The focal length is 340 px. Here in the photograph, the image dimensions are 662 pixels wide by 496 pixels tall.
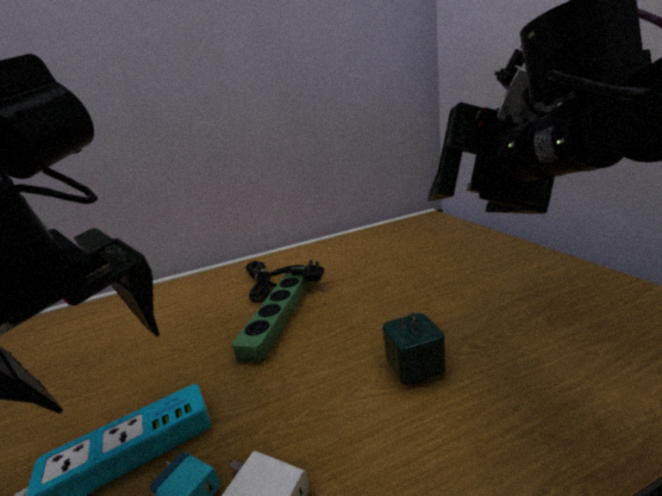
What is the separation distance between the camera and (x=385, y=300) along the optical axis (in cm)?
56.3

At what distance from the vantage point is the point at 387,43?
2.684 feet

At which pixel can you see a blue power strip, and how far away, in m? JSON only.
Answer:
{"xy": [90, 449], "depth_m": 0.331}

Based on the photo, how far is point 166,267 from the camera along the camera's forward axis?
2.630ft

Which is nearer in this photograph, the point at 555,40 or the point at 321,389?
the point at 555,40

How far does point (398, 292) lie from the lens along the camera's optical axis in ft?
1.901

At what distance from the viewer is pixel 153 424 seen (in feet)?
1.157

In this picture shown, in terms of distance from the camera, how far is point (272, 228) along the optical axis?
0.860 metres

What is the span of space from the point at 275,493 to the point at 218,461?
94 mm

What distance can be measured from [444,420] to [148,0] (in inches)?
33.48

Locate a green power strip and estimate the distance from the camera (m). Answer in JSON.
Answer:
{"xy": [264, 325], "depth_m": 0.488}

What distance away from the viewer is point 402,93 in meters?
0.869

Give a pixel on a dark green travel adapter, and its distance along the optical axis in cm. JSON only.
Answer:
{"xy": [416, 348], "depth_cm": 36.3}

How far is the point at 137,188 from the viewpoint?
73.1cm

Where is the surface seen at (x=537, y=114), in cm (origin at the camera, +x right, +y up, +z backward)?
(20.9, 13.6, -34.1)

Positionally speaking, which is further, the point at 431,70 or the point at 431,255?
the point at 431,70

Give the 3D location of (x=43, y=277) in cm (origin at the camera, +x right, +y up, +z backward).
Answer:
(-20.8, -2.2, -24.4)

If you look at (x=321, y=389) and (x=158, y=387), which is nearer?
(x=321, y=389)

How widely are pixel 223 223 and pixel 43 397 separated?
58.9 cm

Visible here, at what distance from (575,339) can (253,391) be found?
0.399m
